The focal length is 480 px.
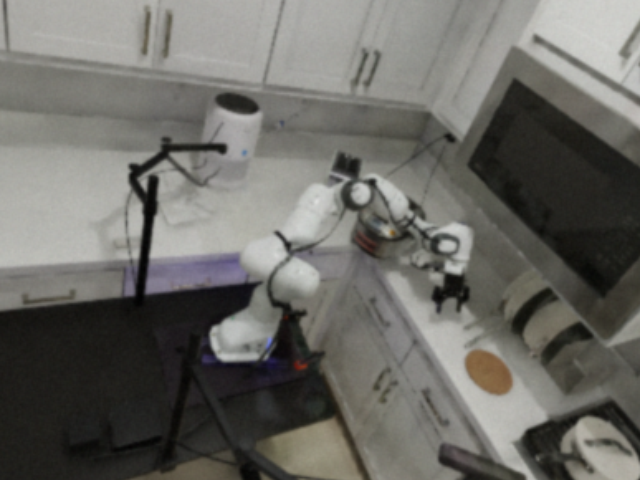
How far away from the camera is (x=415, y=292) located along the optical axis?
1950mm

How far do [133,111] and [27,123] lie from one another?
36.9 centimetres

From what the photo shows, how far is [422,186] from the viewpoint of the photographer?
2652mm

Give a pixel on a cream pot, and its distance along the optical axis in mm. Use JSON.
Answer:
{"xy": [591, 477], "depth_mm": 1363}

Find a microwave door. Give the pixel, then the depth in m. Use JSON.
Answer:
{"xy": [534, 143], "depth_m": 1.348}

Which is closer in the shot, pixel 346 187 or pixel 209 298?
pixel 346 187

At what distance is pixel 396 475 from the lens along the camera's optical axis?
2.03m

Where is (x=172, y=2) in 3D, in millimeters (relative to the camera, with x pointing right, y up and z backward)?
(-441, 730, -1468)

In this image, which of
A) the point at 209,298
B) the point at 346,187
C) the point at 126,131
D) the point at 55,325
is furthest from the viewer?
the point at 126,131

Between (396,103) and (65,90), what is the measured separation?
1.31 metres

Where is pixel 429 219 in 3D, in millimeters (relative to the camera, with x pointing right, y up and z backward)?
(568, 113, -2405)

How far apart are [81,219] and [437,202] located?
5.511ft

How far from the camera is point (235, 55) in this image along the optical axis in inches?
65.34

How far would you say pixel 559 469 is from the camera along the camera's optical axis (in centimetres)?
151.1

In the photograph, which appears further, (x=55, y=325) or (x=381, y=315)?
(x=381, y=315)

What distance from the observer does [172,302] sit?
1.77 m

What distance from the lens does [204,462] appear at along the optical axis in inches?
86.29

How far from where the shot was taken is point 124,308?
5.570ft

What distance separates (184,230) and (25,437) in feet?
2.57
